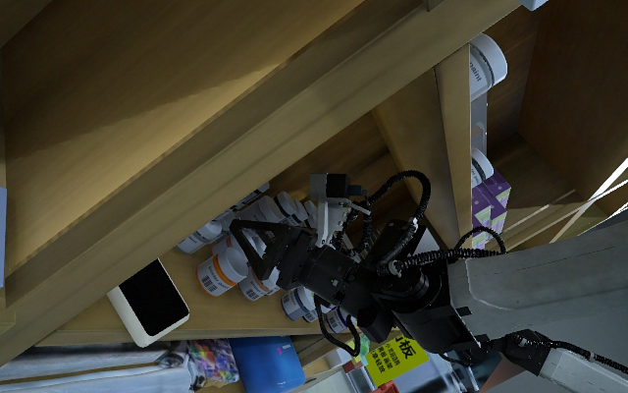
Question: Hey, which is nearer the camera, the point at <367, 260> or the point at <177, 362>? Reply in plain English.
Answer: The point at <367, 260> is nearer the lens.

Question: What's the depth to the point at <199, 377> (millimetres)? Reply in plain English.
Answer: The depth is 858 mm.

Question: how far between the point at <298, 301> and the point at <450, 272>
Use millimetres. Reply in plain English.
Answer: Around 346 mm, point to point.

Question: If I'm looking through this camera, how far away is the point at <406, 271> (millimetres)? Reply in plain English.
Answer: Close to 342 mm.

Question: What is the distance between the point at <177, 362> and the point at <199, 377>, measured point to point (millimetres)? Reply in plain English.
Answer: The distance is about 95 mm.

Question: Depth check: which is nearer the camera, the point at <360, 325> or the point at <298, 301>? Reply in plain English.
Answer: the point at <360, 325>

